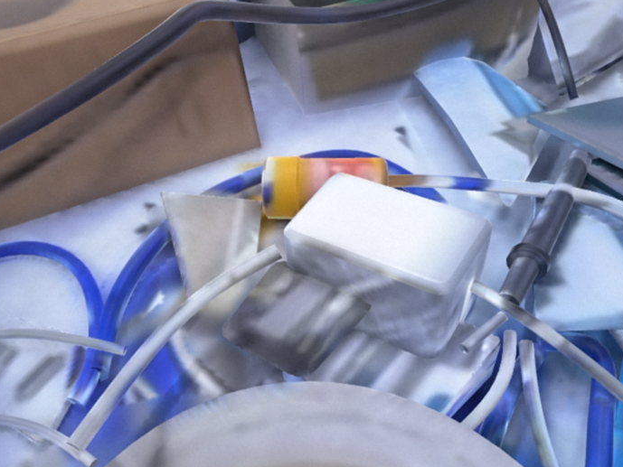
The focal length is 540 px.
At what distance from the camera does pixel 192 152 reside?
0.792ft

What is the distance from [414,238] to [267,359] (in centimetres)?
5.0

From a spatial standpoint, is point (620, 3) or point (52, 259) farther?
point (620, 3)

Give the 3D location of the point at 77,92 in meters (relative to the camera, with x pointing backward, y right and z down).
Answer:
(-0.150, -0.067, -0.040)

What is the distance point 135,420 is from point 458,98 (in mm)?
185

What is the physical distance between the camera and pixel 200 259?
0.635ft

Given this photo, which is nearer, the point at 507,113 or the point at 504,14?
the point at 507,113

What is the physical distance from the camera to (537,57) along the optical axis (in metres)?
0.274

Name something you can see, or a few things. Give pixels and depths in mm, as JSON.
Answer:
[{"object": "blue cable", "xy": [109, 327], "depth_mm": 171}, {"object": "dark grey rod", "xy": [528, 254], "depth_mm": 157}, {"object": "white charger", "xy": [381, 283], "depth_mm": 141}]

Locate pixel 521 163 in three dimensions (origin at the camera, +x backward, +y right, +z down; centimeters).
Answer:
(-20.6, 7.6, -2.6)

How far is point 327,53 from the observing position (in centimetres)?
25.7

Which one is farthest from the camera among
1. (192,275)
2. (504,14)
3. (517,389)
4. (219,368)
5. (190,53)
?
(504,14)

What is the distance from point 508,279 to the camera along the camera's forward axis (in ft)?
0.500

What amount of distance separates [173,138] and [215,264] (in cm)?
7.2

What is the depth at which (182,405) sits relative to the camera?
0.158 m

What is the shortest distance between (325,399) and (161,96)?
0.154 meters

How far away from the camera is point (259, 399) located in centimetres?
12.3

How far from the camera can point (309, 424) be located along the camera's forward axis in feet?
0.392
